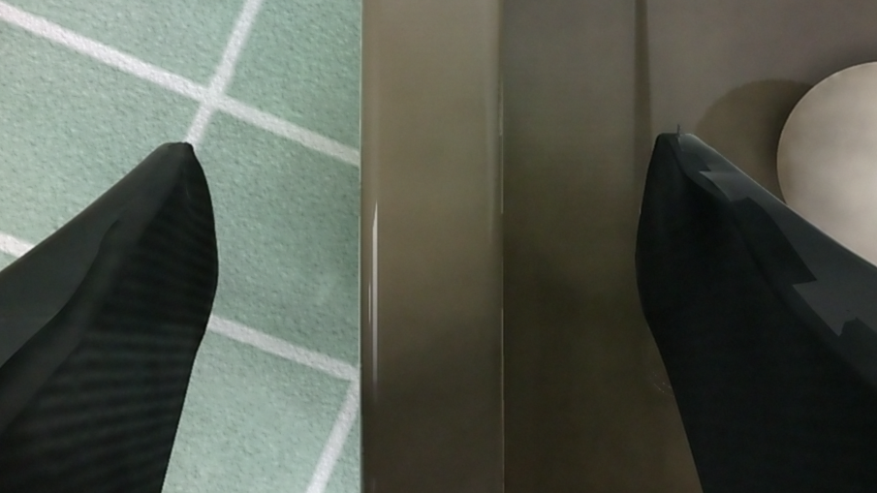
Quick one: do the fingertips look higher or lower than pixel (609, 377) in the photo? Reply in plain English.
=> In the photo, the fingertips appear higher than pixel (609, 377).
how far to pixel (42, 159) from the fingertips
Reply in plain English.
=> Pixel (42, 159) sits 93 mm from the gripper's fingertips.
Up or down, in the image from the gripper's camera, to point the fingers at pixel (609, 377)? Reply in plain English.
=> Aiming the end effector at pixel (609, 377) requires, in the camera image, a move down.
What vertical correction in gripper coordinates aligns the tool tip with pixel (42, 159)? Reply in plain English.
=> In the gripper frame, the vertical correction needed to align with pixel (42, 159) is 25 mm down.
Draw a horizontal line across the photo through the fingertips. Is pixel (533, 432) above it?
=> No.
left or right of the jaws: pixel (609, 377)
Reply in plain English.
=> Pixel (609, 377) is positioned to the gripper's right.
